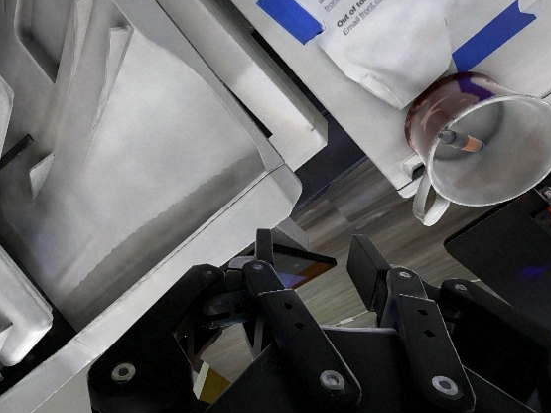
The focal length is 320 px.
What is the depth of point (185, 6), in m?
0.302
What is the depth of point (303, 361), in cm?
7.5
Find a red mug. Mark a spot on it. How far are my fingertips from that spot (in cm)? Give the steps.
Where the fingertips would meet: pixel (308, 246), depth ~ 17.1 cm
Red mug: pixel (512, 140), depth ~ 28.9 cm
Ahead = object depth - fingertip depth = 28.9 - 17.1 = 11.8 cm
Right of the fingertips ~ 20.6 cm
Down from the fingertips ~ -8.6 cm
Distance = sqrt(ahead**2 + right**2 + down**2) = sqrt(11.8**2 + 20.6**2 + (-8.6)**2) = 25.2 cm
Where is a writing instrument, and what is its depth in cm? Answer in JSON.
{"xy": [452, 138], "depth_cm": 23.5}
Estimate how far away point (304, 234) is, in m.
0.509
